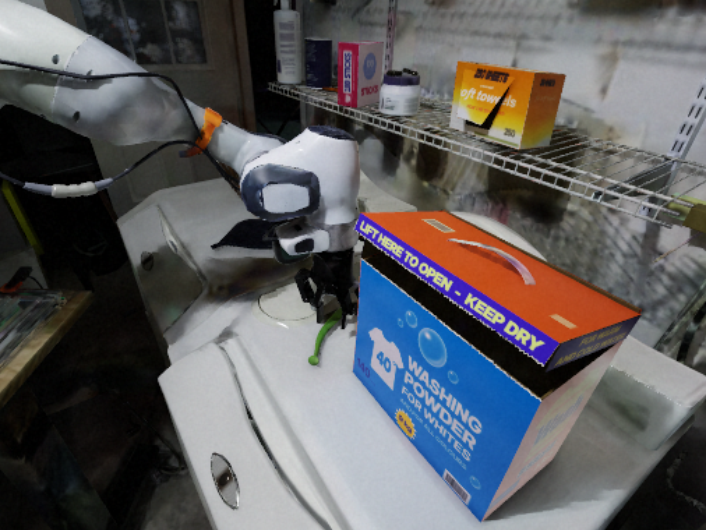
- Checking: how far is the point at (523, 232) from the white bottle near (286, 23), in inches? A rough figure will do. Digits only.
= 37
- How much more distant than the orange box near (509, 113) is the pink box near (359, 60), in inches? A rough figure will do. Digits only.
= 9
- Give an estimate of the distance between the orange box near (509, 113) and the pink box near (359, 60). Report lengths in inches. A rough figure will do. Digits only.
= 17
- Estimate the camera's range to the white bottle near (286, 23). Report lengths in inches. A rough figure will do. Digits only.
= 47
- Report the depth difference of the point at (306, 41) with respect to the detergent box near (458, 353). Report lengths in inches. A rough figure will do. Digits only.
= 29
- How far away does the point at (523, 232) sit from the point where this was shot, in inches? A rough figure will do. Digits only.
= 43
- Does the point at (454, 162) appear closer to the camera than the point at (80, 190) in this picture?
= No.
